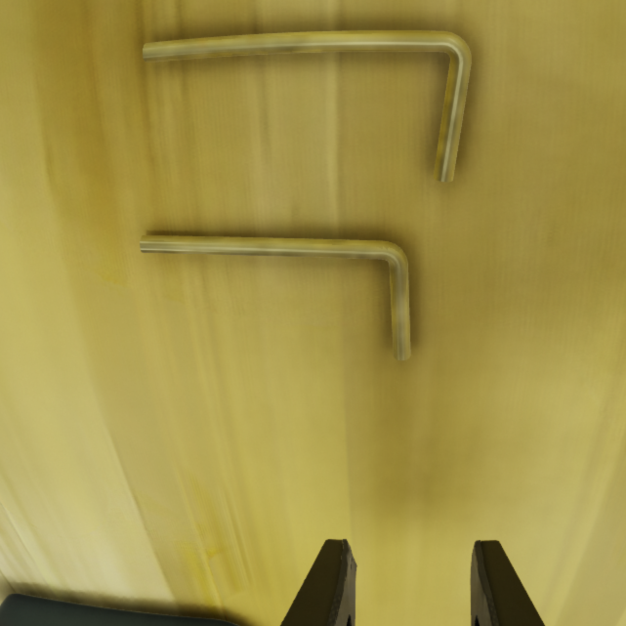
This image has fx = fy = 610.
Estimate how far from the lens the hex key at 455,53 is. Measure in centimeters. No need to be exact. ~14 centimeters
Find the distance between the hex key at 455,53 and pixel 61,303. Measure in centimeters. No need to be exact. ~15 centimeters
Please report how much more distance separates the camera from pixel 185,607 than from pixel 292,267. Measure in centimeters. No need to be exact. ~11 centimeters
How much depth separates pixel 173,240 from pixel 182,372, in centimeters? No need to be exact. ~3 centimeters
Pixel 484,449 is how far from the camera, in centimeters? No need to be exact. ~21 centimeters
